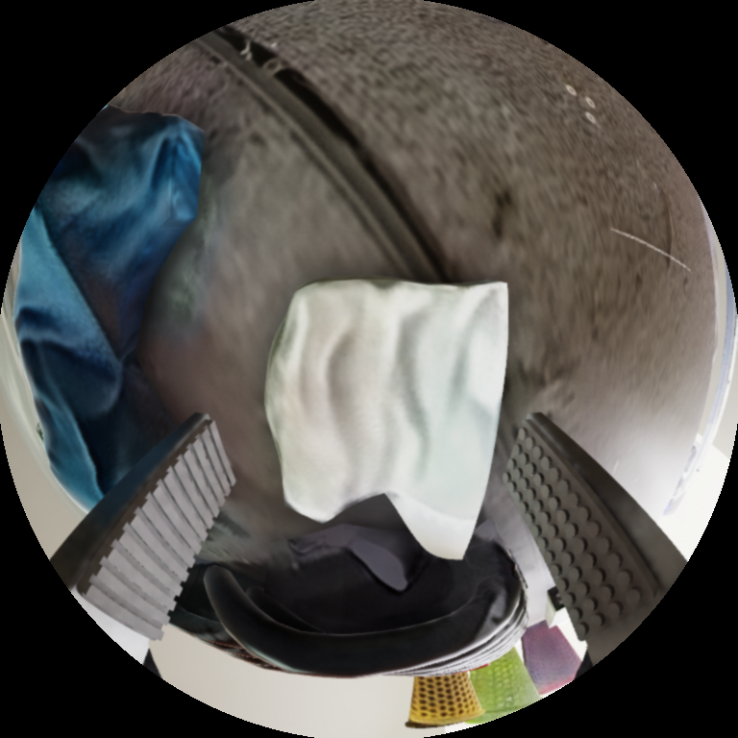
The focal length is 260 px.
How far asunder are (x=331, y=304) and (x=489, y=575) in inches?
5.15

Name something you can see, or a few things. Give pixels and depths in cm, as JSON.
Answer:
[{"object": "blue cloth", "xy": [94, 276], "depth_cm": 4.9}, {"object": "white rag", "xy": [340, 440], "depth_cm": 8.3}]

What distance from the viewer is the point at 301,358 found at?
0.238ft

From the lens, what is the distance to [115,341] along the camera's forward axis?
67 millimetres

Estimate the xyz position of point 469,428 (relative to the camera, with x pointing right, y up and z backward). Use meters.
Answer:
(0.032, -0.019, -0.076)

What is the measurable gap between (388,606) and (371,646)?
0.037 m

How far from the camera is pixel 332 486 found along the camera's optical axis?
90 mm

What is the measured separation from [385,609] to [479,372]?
108mm

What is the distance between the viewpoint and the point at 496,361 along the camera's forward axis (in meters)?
0.071

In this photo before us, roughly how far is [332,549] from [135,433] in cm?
10.7

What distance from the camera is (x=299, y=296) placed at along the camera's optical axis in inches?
2.75

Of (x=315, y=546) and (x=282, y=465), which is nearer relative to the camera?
(x=282, y=465)

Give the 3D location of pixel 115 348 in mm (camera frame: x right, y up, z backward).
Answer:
(-104, 8, -69)

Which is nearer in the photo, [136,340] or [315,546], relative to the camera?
[136,340]

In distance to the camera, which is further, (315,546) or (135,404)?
(315,546)

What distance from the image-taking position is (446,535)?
0.077 m

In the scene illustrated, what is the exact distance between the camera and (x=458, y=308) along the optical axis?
0.225 feet

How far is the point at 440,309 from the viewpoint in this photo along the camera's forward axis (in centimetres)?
6.9
